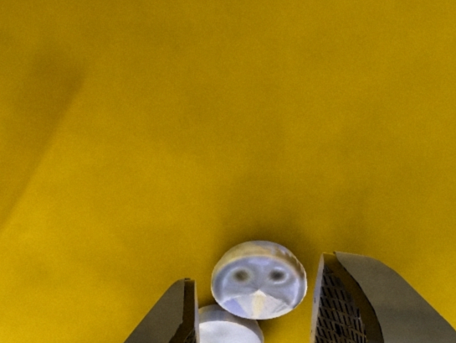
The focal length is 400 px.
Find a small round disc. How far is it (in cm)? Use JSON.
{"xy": [280, 283], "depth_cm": 10.6}
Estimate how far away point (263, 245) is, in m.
0.105
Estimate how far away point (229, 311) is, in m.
0.112
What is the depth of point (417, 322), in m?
0.062
